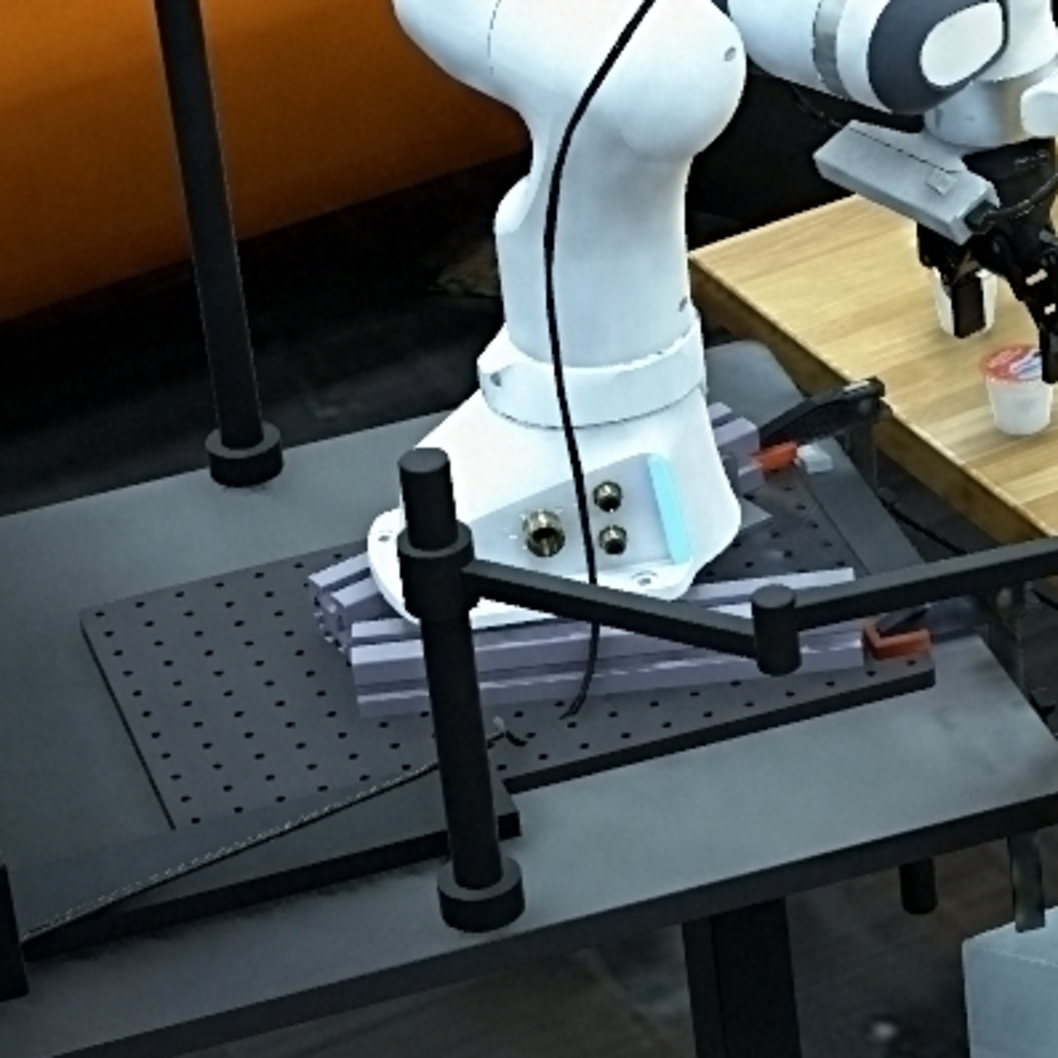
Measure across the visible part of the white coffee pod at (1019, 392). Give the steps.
Real size ≈ 5.9 cm
Endpoints: (1005, 346), (1032, 434)
Apparent size = √((1032 - 1005)² + (434 - 346)²) = 92 px
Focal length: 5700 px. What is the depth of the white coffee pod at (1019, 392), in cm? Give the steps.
Distance = focal length · real size / apparent size = 5700 · 5.9 / 92 = 365.5 cm
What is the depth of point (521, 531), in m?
3.352
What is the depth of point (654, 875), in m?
3.229
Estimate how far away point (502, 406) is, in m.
3.355
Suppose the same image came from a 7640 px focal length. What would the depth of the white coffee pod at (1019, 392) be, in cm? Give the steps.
Distance = focal length · real size / apparent size = 7640 · 5.9 / 92 = 490.0 cm
